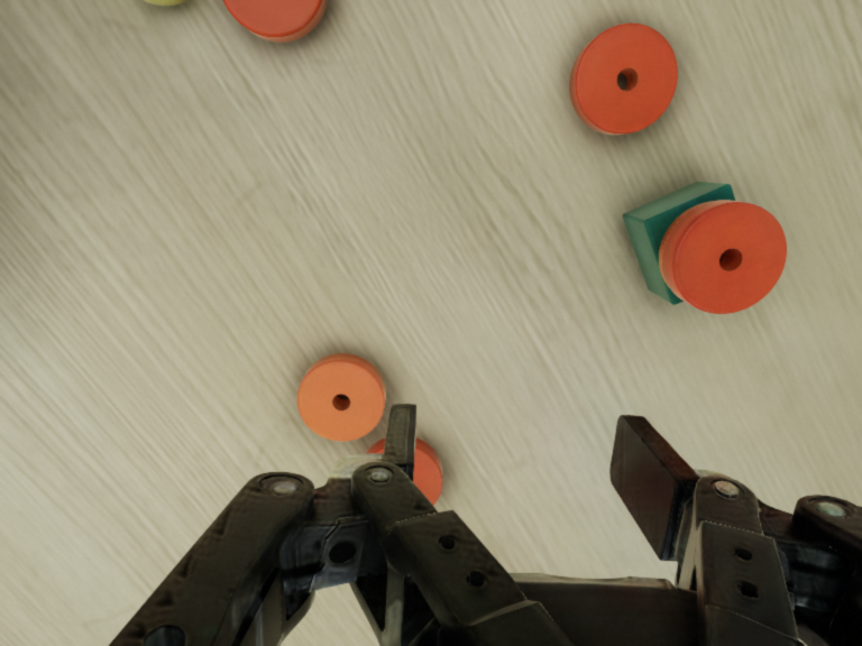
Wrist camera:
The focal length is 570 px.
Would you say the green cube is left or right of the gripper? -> Right.
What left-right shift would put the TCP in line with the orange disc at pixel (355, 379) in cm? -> Left: 5.3cm.
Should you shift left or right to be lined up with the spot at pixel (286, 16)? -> Left.
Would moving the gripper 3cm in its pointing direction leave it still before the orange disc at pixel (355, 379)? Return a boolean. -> True
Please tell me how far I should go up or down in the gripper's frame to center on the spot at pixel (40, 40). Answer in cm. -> Up: 12.0cm.
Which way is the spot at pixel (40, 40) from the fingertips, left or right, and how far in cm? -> Left: 16.2cm.
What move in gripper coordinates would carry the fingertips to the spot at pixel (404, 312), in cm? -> Left: 3.3cm, up: 1.9cm and forward: 7.2cm.
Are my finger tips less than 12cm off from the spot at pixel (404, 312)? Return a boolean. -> True
